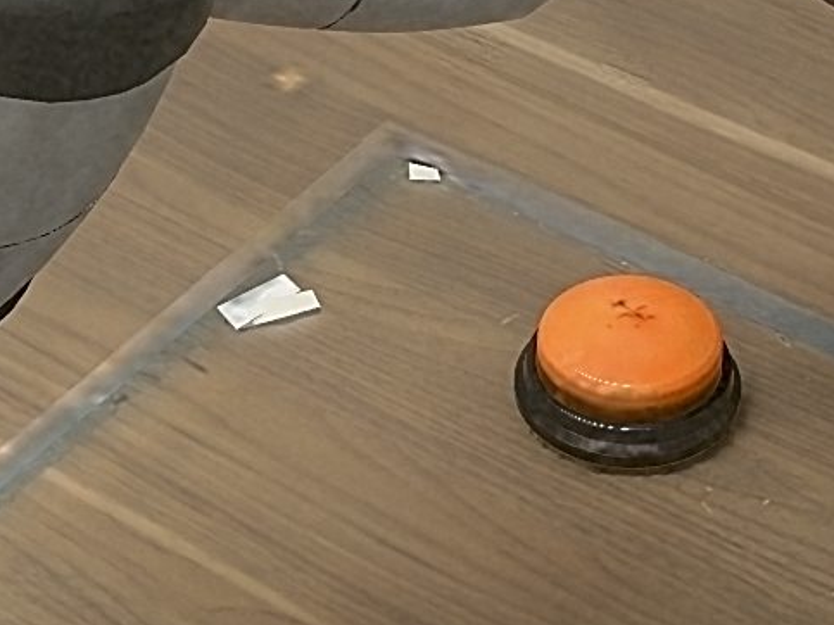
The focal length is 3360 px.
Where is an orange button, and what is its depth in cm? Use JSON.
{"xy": [593, 404], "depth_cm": 128.0}
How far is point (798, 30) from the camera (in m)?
1.52
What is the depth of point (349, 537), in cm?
125.9
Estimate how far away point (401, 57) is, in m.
1.50
